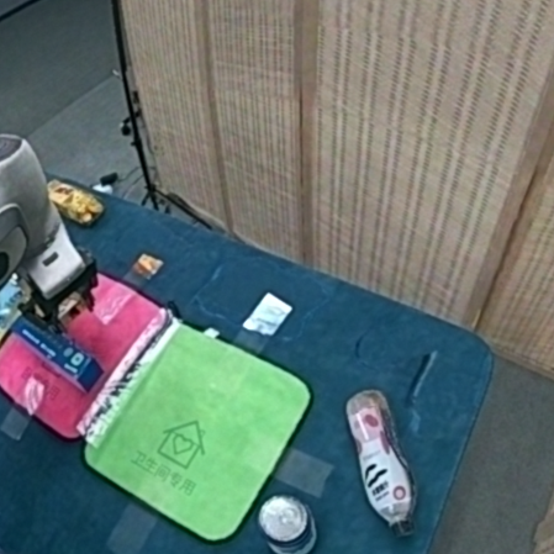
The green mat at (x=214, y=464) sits 26.8 inches from the camera.
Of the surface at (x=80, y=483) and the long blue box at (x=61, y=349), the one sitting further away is the long blue box at (x=61, y=349).
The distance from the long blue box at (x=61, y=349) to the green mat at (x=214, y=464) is 13.2 inches.
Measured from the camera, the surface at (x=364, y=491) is 24.8 inches away.
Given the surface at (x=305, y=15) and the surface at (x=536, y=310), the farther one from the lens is the surface at (x=536, y=310).
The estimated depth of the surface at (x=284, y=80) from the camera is 45.0 inches.
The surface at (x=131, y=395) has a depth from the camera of 30.3 inches.
